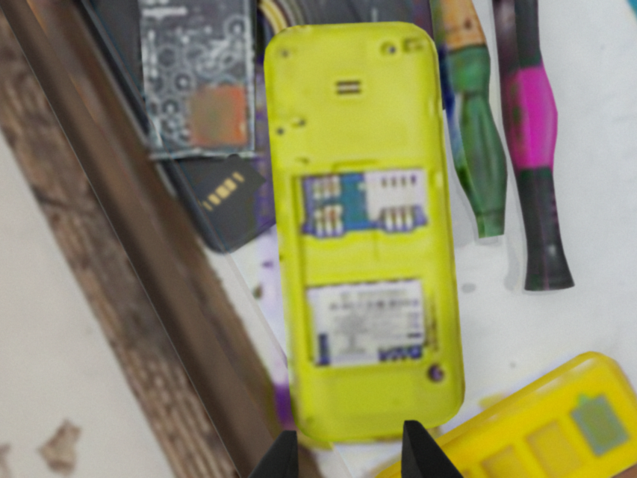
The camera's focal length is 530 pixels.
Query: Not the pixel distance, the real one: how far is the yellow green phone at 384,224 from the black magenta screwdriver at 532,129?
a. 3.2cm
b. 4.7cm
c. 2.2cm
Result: b
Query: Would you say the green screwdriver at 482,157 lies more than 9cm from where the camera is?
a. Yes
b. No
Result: a
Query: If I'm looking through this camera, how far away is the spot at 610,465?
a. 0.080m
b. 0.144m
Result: b
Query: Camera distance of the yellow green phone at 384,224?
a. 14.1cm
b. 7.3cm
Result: a
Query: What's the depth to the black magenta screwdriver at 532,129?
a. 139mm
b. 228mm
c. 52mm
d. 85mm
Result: a
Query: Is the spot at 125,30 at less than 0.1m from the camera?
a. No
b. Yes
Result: a
